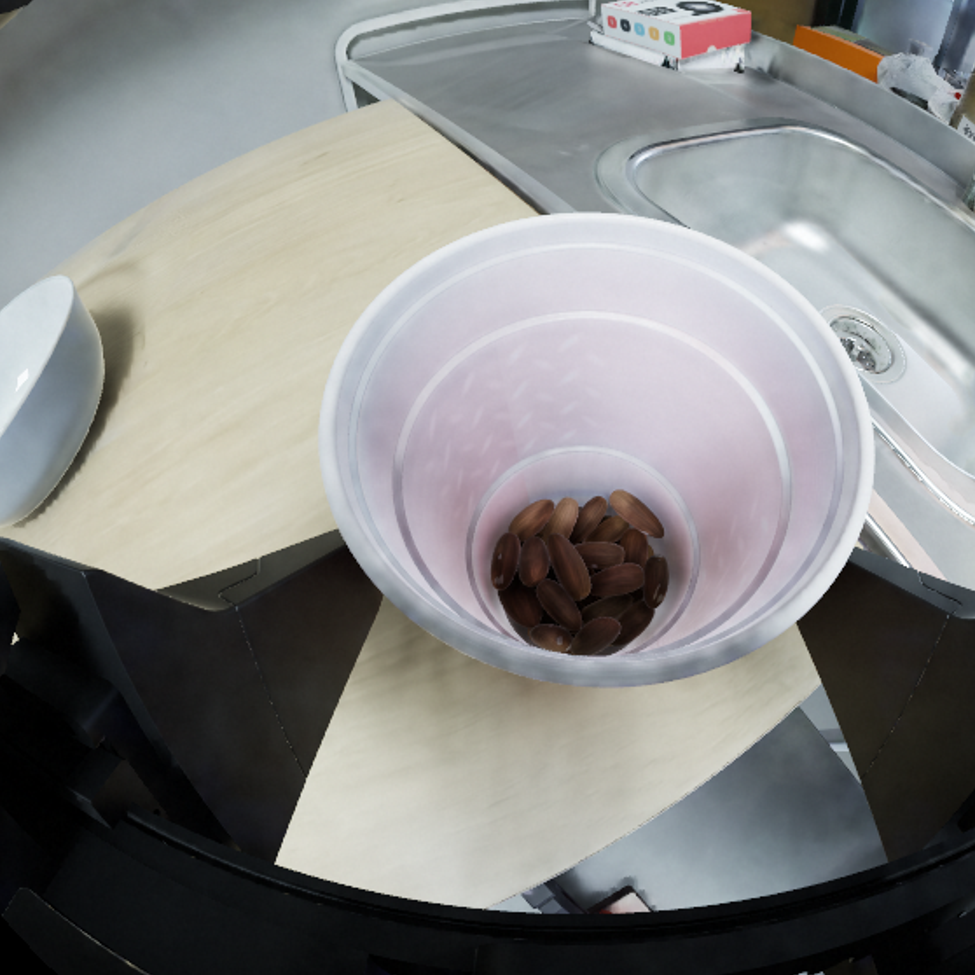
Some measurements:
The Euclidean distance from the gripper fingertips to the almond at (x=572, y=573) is 5 cm.
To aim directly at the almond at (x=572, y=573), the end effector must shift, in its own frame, down.
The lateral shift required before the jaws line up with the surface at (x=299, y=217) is 21 cm left.
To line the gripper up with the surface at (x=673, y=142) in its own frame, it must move 20 cm up.
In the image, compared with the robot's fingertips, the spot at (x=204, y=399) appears higher.
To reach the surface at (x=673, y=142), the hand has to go right.
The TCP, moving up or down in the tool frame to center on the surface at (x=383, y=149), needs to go 19 cm up.
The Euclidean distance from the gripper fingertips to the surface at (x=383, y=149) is 43 cm.
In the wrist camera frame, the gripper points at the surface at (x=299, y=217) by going up.
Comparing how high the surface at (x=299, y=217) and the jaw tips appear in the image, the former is higher.
